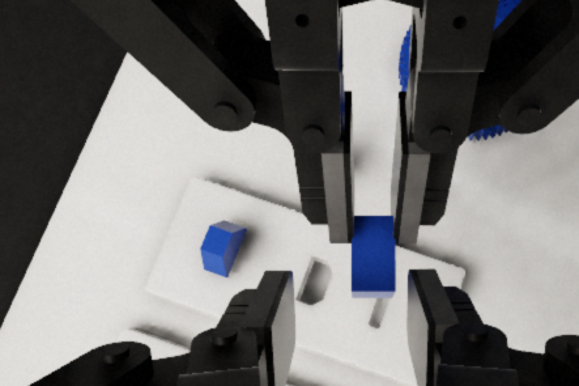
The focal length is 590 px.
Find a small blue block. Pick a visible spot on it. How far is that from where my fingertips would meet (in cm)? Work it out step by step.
Where the fingertips would meet: pixel (351, 313), depth ≈ 15.2 cm
Small blue block: pixel (221, 242), depth ≈ 21.6 cm
Ahead = object depth − fingertip depth = 21.6 − 15.2 = 6.4 cm
Right of the fingertips ≈ -5.0 cm
Down from the fingertips ≈ -2.0 cm
Total distance = √(ahead² + right² + down²) = √(6.4² + (-5.0)² + (-2.0)²) = 8.4 cm
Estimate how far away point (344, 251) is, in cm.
23.4
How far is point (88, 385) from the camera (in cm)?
9.6
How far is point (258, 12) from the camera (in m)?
0.260
